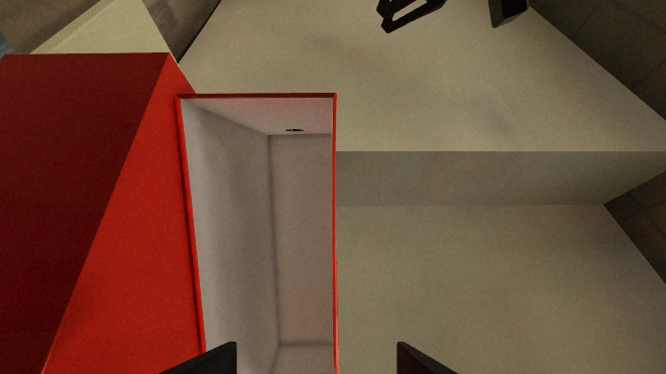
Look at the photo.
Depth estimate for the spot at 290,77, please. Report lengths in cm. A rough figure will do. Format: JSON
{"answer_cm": 141}
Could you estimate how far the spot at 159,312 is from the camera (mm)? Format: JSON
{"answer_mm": 153}
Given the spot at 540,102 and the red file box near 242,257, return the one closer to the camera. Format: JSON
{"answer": "red file box near 242,257"}
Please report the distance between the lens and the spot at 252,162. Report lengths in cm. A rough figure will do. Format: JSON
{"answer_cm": 33}
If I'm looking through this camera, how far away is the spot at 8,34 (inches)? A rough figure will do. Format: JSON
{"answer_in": 29}
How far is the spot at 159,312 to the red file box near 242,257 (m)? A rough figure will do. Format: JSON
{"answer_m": 0.13}
